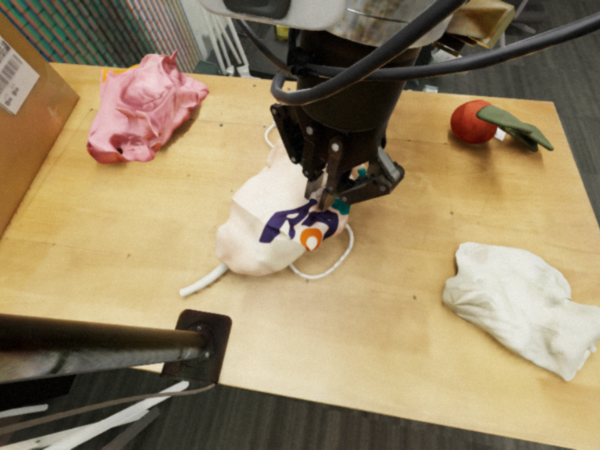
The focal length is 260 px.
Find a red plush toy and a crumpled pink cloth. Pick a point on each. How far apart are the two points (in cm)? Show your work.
Red plush toy: at (478, 123), depth ≈ 44.3 cm
Crumpled pink cloth: at (141, 91), depth ≈ 47.9 cm
Gap across the image ≈ 60.2 cm
Depth gap = 47.9 - 44.3 = 3.6 cm
Distance = sqrt(gap across the image^2 + depth gap^2) = sqrt(60.2^2 + 3.6^2) = 60.3 cm
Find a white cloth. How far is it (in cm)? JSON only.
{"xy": [552, 332], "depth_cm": 32.8}
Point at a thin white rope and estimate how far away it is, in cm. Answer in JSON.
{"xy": [295, 269], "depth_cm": 39.5}
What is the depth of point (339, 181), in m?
0.24
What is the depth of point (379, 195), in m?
0.21
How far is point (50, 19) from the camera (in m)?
0.86
